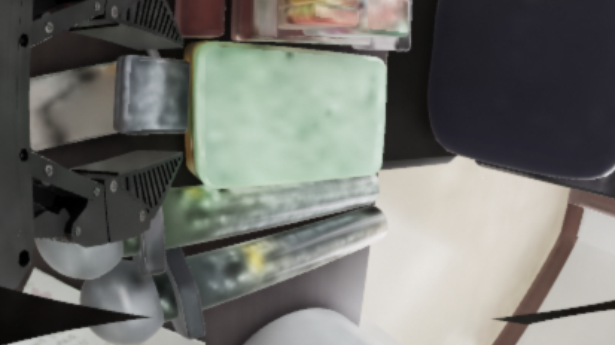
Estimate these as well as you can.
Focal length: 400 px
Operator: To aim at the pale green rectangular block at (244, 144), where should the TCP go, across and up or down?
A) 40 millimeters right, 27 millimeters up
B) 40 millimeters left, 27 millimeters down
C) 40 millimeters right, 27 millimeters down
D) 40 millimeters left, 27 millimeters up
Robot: C) 40 millimeters right, 27 millimeters down
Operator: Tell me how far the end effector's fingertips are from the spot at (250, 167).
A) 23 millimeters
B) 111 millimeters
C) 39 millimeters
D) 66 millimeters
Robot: D) 66 millimeters
